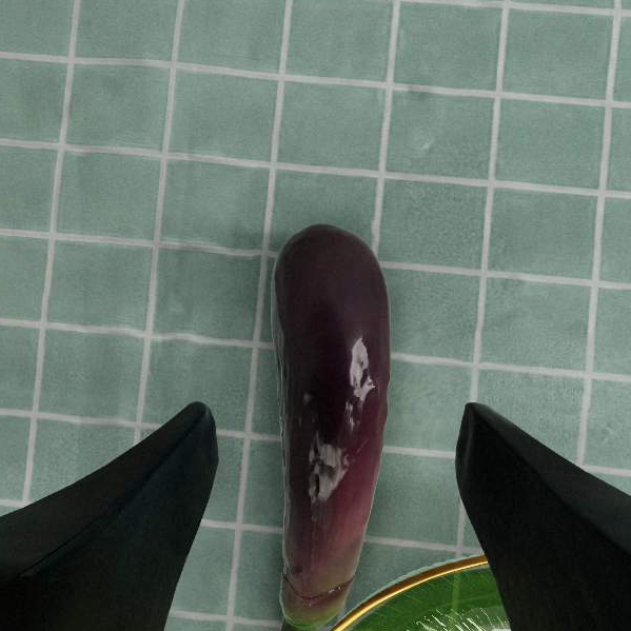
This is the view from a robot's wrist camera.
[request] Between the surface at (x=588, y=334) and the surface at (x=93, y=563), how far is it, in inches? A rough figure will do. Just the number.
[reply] 7
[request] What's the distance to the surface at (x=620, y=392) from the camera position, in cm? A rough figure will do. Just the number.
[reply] 17
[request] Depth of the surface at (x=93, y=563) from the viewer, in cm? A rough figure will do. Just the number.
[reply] 6
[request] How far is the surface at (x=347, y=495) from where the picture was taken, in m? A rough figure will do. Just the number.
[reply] 0.14
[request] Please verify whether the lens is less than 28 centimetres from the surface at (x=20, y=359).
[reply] Yes.
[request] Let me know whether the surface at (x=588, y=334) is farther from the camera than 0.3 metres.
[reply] No.
